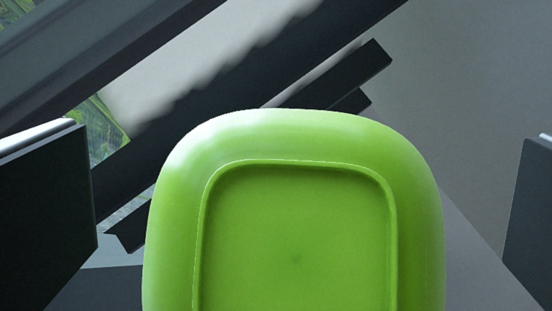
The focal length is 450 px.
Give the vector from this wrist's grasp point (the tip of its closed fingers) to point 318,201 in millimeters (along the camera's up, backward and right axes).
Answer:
(-3, -17, 5)

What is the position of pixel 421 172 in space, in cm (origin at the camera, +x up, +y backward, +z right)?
(-0.5, -12.2, 4.0)

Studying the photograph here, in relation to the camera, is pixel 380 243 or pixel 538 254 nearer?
pixel 538 254

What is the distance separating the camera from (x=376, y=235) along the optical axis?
111 millimetres

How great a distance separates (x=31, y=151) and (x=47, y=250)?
0.060 feet

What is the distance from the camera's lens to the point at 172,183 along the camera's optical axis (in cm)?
12.1

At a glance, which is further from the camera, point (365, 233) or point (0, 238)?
point (365, 233)

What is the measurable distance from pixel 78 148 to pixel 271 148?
0.05 meters

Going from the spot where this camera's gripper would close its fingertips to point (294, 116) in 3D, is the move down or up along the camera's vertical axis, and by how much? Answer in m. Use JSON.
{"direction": "up", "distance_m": 0.020}

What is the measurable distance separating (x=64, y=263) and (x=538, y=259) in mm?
89

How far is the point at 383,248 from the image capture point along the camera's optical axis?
0.361 ft

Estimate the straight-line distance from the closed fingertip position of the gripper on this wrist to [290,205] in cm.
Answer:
1.8

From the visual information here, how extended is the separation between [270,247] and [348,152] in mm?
32

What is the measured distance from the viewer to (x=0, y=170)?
65 mm

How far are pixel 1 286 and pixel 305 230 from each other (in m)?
0.07

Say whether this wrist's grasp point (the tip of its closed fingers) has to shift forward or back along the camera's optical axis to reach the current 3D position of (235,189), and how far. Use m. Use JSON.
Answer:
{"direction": "forward", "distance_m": 0.018}

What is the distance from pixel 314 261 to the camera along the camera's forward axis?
0.360 feet

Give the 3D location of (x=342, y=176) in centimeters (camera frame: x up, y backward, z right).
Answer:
(-0.5, -11.3, 1.7)

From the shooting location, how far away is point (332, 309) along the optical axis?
0.353ft

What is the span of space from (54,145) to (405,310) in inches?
3.39

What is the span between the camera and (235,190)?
113 mm

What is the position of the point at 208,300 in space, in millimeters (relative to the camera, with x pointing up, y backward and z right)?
(-35, -109, -17)

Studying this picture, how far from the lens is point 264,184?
0.372 feet

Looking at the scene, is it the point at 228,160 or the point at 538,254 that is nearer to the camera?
the point at 538,254

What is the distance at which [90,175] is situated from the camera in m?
0.09
